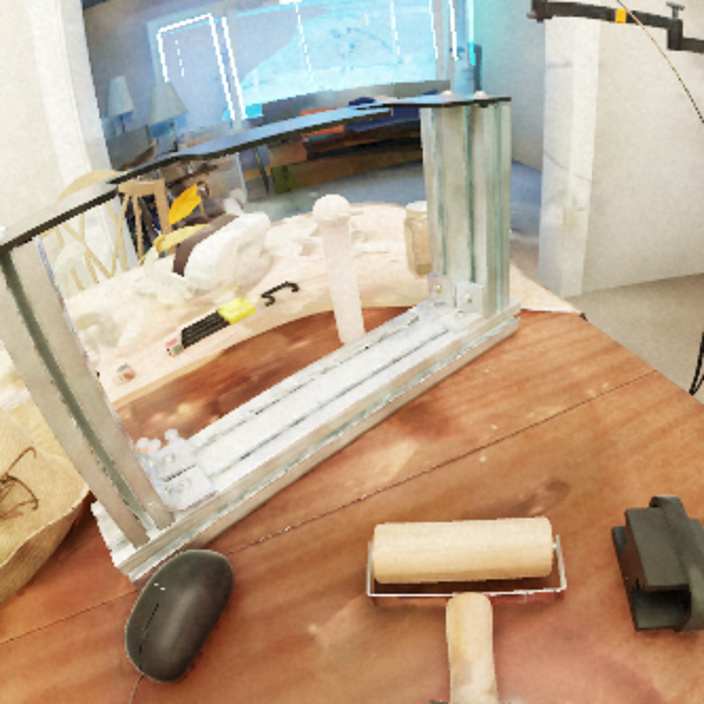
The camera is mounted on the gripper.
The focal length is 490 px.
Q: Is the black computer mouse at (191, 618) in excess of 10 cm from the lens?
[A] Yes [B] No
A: [A] Yes
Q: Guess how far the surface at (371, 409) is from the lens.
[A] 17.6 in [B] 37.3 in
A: [A] 17.6 in
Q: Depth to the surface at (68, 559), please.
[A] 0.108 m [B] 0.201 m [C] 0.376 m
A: [C] 0.376 m
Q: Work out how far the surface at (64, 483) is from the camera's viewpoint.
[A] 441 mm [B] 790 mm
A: [A] 441 mm
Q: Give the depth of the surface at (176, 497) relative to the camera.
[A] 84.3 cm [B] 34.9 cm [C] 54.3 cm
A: [B] 34.9 cm
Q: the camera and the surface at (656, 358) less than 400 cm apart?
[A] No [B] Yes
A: [B] Yes
